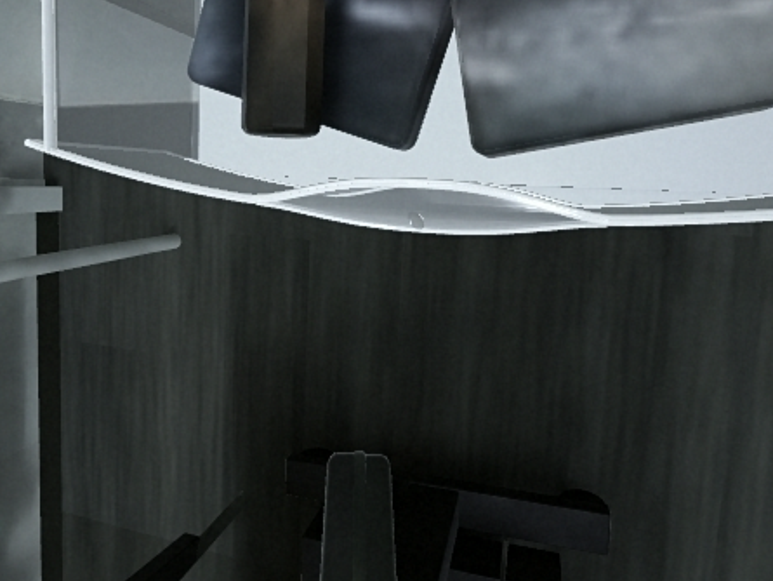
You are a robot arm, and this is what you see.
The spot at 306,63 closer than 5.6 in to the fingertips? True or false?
True.
